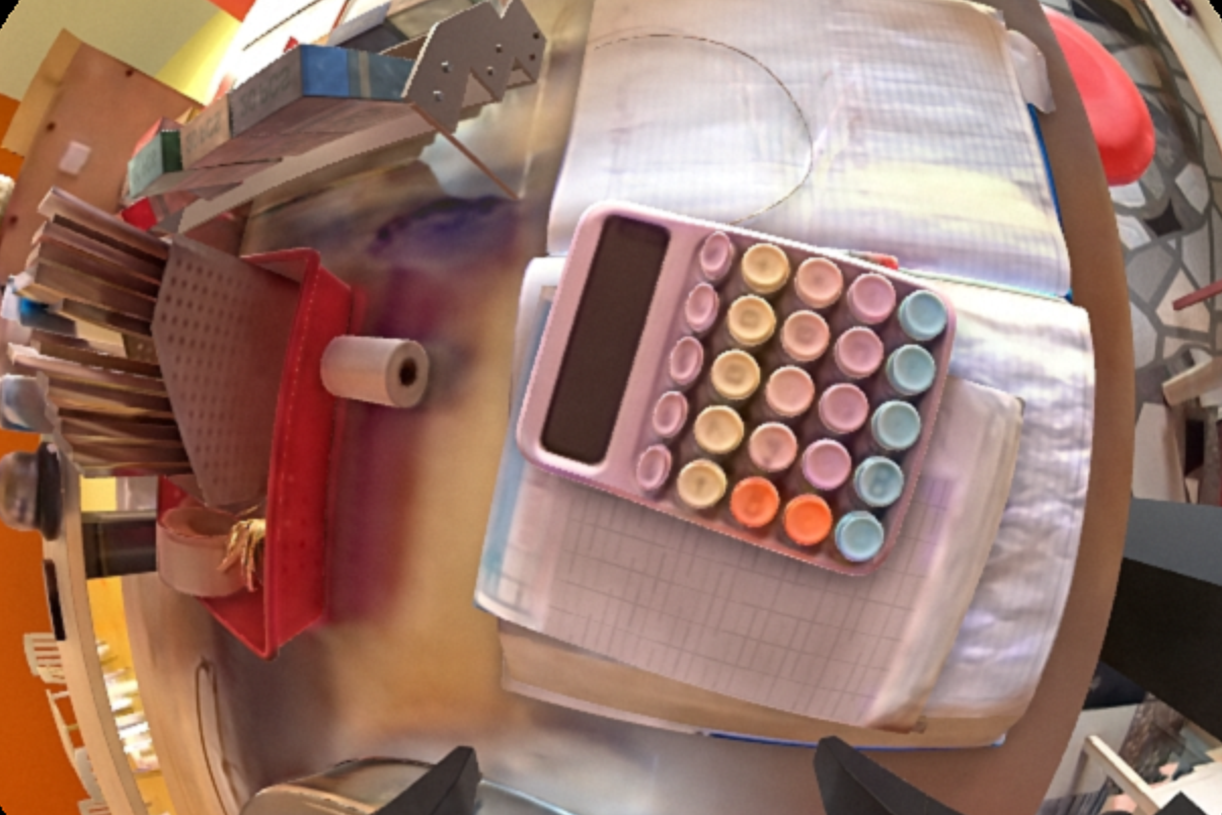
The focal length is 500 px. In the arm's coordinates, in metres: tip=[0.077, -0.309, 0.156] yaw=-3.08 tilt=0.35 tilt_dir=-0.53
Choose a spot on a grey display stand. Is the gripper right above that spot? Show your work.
Grey display stand: pixel (461, 57)
Going straight down, the gripper lands at: (700, 642)
Error right in the picture ≈ -0.104 m
Error up in the picture ≈ 0.270 m
Picture right, in the arm's axes = (cos(yaw), sin(yaw)) = (cos(-3.08), sin(-3.08)) = (-0.998, -0.062)
Picture up, in the arm's axes = (-sin(yaw), cos(yaw)) = (0.062, -0.998)
Move = error right × picture right + error up × picture up = -0.104 × (-0.998, -0.062) + 0.270 × (0.062, -0.998) = (0.121, -0.263) m
Goal = tip + move = (0.077, -0.309) + (0.121, -0.263) = (0.198, -0.572) m
Length of the move = √(0.121² + (-0.263)²) = 0.289 m
Lined up (within 0.02 m)? 0.289 ≥ 0.02, so no
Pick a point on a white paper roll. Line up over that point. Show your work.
White paper roll: pixel (375, 363)
Going straight down, the gripper lands at: (700, 642)
Error right in the picture ≈ -0.170 m
Error up in the picture ≈ 0.125 m
Picture right, in the arm's axes = (cos(yaw), sin(yaw)) = (cos(-3.08), sin(-3.08)) = (-0.998, -0.062)
Picture up, in the arm's axes = (-sin(yaw), cos(yaw)) = (0.062, -0.998)
Move = error right × picture right + error up × picture up = -0.170 × (-0.998, -0.062) + 0.125 × (0.062, -0.998) = (0.177, -0.114) m
Goal = tip + move = (0.077, -0.309) + (0.177, -0.114) = (0.254, -0.423) m
Length of the move = √(0.177² + (-0.114)²) = 0.211 m
Already lined up (within 0.02 m)? 0.211 ≥ 0.02, so no
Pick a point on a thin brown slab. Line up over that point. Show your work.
Thin brown slab: pixel (112, 297)
Going straight down, the gripper lands at: (700, 642)
Error right in the picture ≈ -0.292 m
Error up in the picture ≈ 0.157 m
Picture right, in the arm's axes = (cos(yaw), sin(yaw)) = (cos(-3.08), sin(-3.08)) = (-0.998, -0.062)
Picture up, in the arm's axes = (-sin(yaw), cos(yaw)) = (0.062, -0.998)
Move = error right × picture right + error up × picture up = -0.292 × (-0.998, -0.062) + 0.157 × (0.062, -0.998) = (0.301, -0.139) m
Goal = tip + move = (0.077, -0.309) + (0.301, -0.139) = (0.378, -0.448) m
Length of the move = √(0.301² + (-0.139)²) = 0.332 m
Already lined up (within 0.02 m)? 0.332 ≥ 0.02, so no
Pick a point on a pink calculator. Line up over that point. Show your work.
Pink calculator: pixel (799, 392)
Going straight down, the gripper lands at: (700, 642)
Error right in the picture ≈ 0.035 m
Error up in the picture ≈ 0.098 m
Picture right, in the arm's axes = (cos(yaw), sin(yaw)) = (cos(-3.08), sin(-3.08)) = (-0.998, -0.062)
Picture up, in the arm's axes = (-sin(yaw), cos(yaw)) = (0.062, -0.998)
Move = error right × picture right + error up × picture up = 0.035 × (-0.998, -0.062) + 0.098 × (0.062, -0.998) = (-0.029, -0.100) m
Goal = tip + move = (0.077, -0.309) + (-0.029, -0.100) = (0.048, -0.409) m
Length of the move = √((-0.029)² + (-0.100)²) = 0.104 m
Already lined up (within 0.02 m)? 0.104 ≥ 0.02, so no
